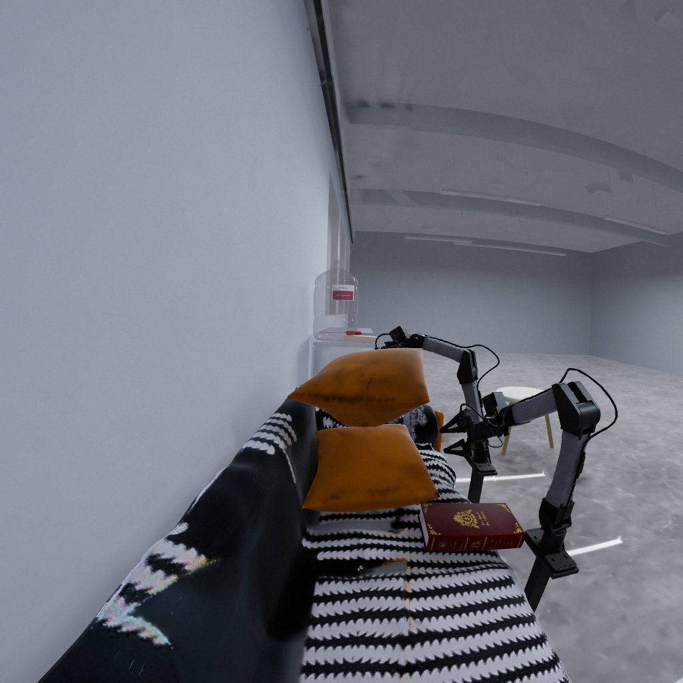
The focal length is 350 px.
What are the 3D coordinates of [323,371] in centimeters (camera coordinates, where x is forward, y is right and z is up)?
(110.0, -5.7, -9.4)

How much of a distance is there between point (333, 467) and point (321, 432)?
320mm

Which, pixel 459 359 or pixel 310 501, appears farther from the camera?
pixel 459 359

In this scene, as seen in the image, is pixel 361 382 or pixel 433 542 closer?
pixel 433 542

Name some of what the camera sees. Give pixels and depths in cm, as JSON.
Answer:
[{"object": "orange pillow", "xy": [345, 393], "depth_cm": 94.6}, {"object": "water jug", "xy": [335, 317], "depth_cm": 202.3}, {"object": "red hardcover book", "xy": [446, 532], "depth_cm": 79.7}]

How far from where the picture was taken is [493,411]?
3.241ft

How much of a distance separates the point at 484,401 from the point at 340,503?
0.531 m

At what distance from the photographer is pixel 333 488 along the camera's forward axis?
3.174 feet

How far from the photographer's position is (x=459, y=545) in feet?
2.538

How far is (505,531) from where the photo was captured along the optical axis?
78.4cm

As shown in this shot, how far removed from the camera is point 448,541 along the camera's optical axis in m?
0.775

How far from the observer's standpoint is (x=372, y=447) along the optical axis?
1.139 meters

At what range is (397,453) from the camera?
1103mm

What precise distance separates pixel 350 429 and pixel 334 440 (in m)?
0.101

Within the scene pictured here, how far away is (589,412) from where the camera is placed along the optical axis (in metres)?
0.660

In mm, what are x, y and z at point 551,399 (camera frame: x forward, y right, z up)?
(753, 511, -142)

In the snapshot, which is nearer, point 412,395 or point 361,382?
point 412,395

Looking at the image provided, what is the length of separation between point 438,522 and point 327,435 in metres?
0.564
